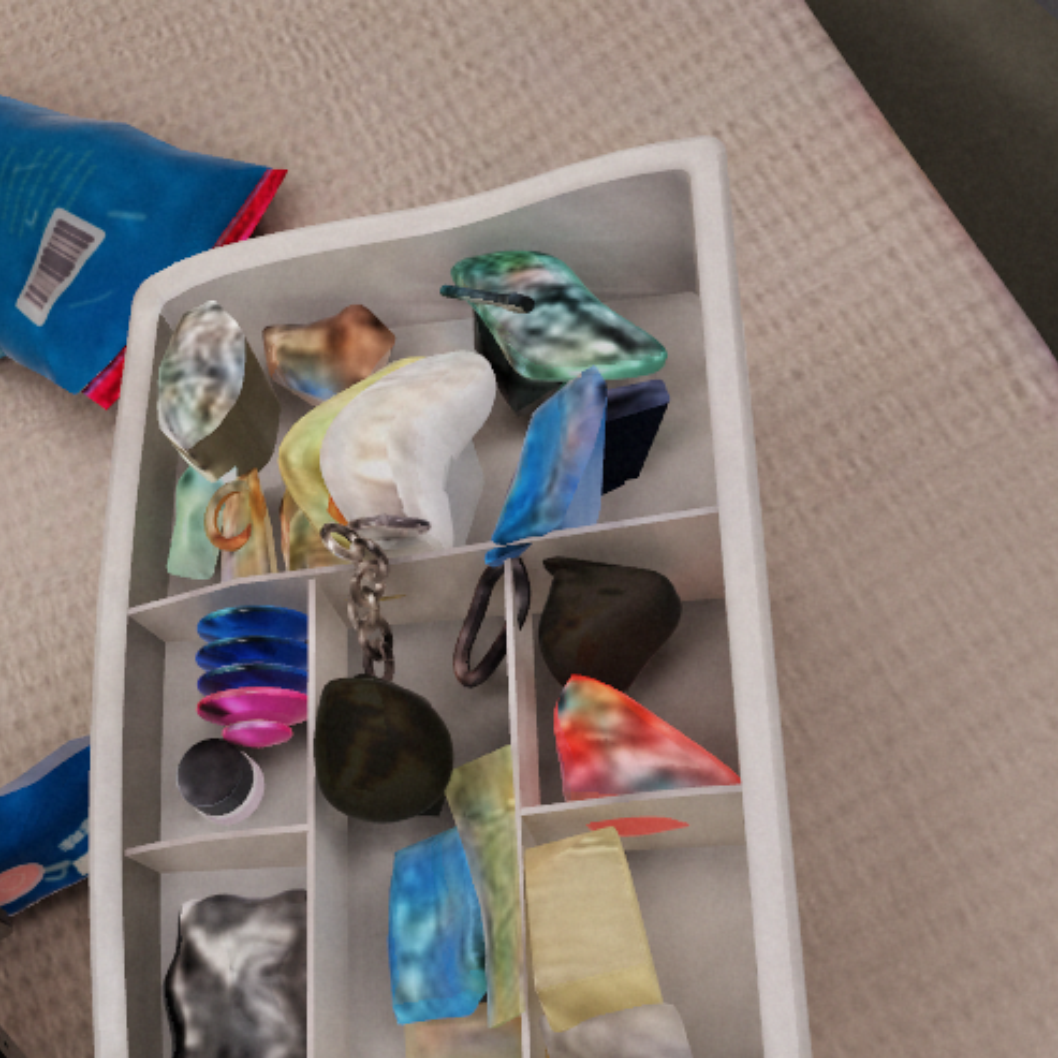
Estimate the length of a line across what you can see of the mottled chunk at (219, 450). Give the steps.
Real span ≈ 6.0 cm
Edge pixels: (219, 304), (219, 548)
Span in pixels = 548 - 304 = 244 px
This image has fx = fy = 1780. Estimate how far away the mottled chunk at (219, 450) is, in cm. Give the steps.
Distance from the camera = focal length · real span / span in pixels = 1780 · 6.0 / 244 = 43.8 cm
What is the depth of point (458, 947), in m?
0.377
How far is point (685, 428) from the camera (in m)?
0.431
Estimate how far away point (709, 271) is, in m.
0.383
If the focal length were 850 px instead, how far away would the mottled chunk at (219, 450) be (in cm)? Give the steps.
Distance from the camera = focal length · real span / span in pixels = 850 · 6.0 / 244 = 20.9 cm
